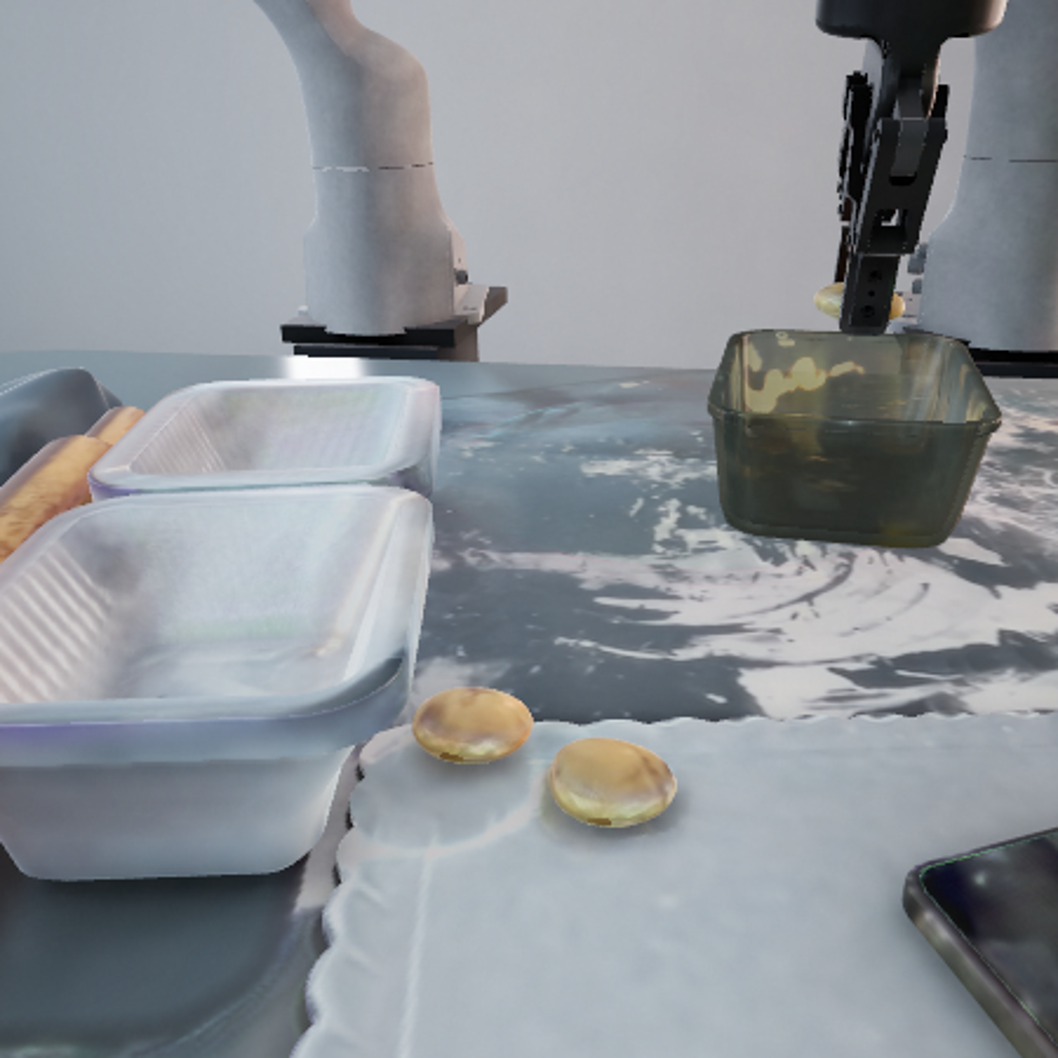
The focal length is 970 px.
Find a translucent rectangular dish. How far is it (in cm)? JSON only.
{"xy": [786, 410], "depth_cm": 61.0}
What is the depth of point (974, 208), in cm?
76.9
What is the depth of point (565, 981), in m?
0.248
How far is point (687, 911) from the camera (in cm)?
26.8
